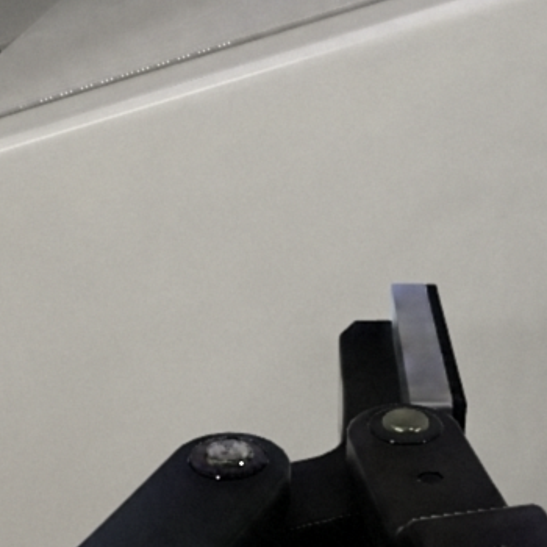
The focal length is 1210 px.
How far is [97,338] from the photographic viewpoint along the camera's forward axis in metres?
0.391

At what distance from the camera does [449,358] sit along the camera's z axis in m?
0.141

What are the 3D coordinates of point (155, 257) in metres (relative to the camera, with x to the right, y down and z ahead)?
(-0.036, -0.005, 0.380)

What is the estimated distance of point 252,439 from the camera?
12.2 cm

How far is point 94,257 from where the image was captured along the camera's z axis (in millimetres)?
381

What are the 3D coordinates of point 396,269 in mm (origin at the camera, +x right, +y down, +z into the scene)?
(39, -1, 378)

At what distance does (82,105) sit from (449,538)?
0.988 feet

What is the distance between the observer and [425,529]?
0.098 meters

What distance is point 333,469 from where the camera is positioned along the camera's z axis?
0.412 ft

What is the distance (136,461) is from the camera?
40.9 cm

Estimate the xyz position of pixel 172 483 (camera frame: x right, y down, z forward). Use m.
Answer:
(-0.009, 0.020, 0.115)

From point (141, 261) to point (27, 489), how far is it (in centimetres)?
9.4

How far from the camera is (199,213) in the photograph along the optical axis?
373 millimetres

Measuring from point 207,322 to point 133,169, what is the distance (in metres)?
0.055

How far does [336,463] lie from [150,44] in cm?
34.9

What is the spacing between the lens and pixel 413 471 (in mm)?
116
